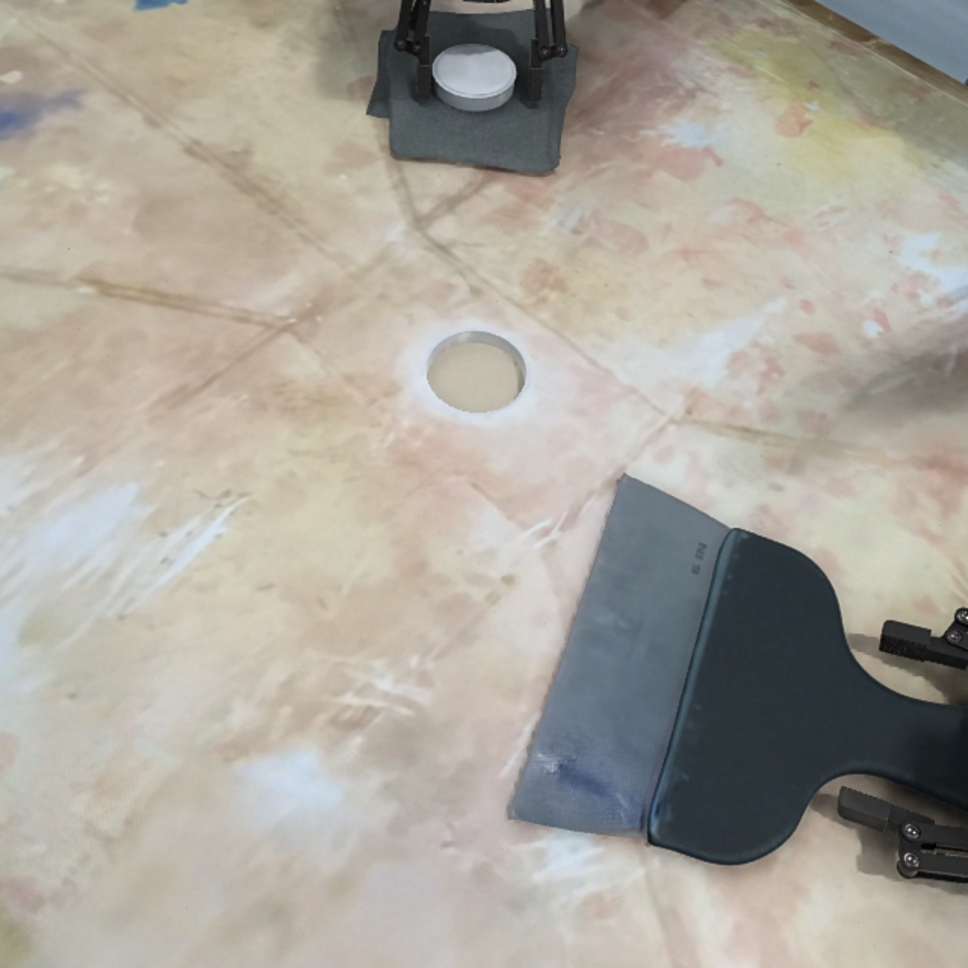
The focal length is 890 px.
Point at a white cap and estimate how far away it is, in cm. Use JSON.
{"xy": [460, 88], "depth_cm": 53.9}
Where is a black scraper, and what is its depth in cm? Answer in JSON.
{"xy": [725, 661], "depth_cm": 37.9}
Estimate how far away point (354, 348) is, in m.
0.46
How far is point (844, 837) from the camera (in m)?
0.35
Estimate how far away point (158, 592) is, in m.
0.39
